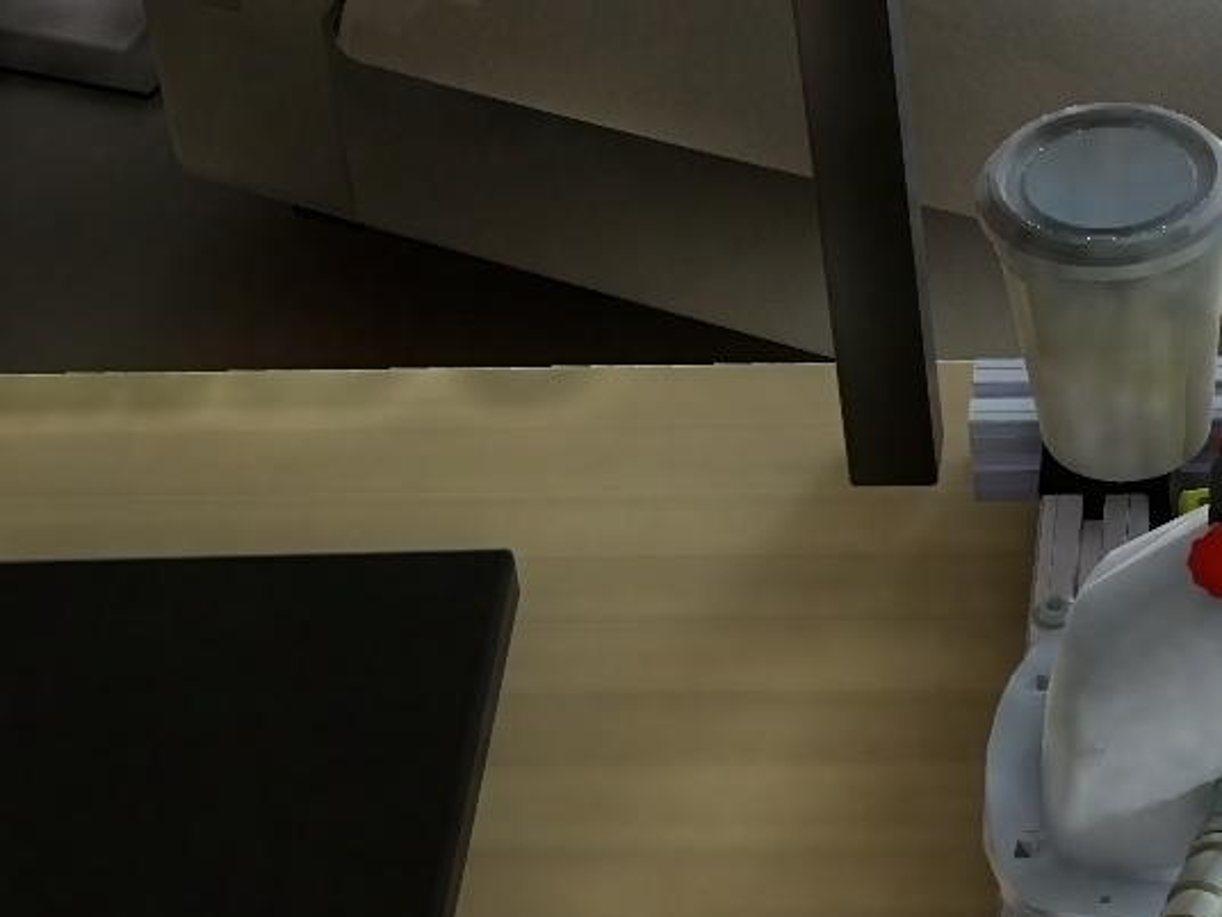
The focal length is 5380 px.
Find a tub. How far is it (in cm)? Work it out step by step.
Position in the image: (1104, 341)
Endpoints: (1109, 103), (1109, 481)
Size in pixels = 481 - 103 = 378 px
Physical size ≈ 13.4 cm
Distance from the camera = focal length × physical size / size in pixels = 5380 × 13.4 / 378 = 190.7 cm
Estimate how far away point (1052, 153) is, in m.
1.873
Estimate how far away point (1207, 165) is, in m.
1.864
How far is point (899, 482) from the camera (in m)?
1.985
